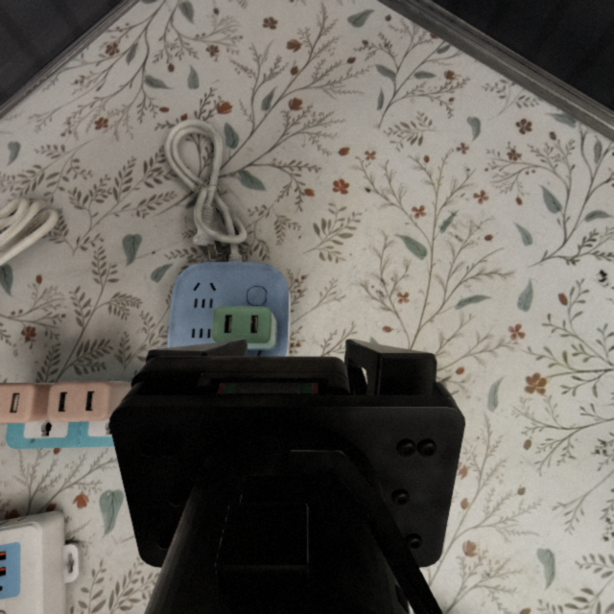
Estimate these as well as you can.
### Camera-wise, the surface at (250, 460) or the bundled white cable at (11, 238), which is closer? Answer in a sentence.
The surface at (250, 460) sits closer.

### From where the camera stands, is the surface at (134, 272) or the green plug at (238, 318) closer? Answer in a sentence.
It's the green plug at (238, 318).

### Depth comparison between the surface at (380, 122) and the surface at (47, 500): which is farther? Answer in a sentence.
It's the surface at (380, 122).

